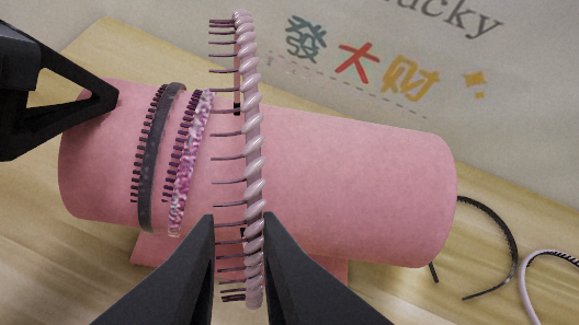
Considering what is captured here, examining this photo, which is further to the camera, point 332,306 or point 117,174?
point 117,174

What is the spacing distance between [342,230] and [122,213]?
155 millimetres

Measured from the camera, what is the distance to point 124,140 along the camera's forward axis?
0.23 metres

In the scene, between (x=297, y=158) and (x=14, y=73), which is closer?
(x=14, y=73)

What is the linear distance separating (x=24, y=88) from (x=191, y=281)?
4.96 inches

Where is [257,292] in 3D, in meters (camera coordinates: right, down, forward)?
(-0.012, 0.050, 0.137)

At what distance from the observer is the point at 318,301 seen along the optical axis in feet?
0.22

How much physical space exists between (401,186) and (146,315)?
21.4 centimetres

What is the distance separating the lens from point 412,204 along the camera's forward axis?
0.819 ft

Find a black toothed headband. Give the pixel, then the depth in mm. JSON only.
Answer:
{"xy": [147, 163], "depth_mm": 227}

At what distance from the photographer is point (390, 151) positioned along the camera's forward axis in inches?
10.16

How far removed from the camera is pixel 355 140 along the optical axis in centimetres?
25.8

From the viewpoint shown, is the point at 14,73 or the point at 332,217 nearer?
the point at 14,73

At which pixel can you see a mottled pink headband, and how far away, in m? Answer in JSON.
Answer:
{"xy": [178, 208], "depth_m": 0.238}

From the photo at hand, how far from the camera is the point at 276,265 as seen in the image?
85 mm

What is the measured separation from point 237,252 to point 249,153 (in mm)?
310

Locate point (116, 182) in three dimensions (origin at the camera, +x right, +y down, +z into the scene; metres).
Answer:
(-0.115, 0.013, 0.232)

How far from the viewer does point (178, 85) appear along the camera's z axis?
261mm

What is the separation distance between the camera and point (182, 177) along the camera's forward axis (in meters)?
0.23
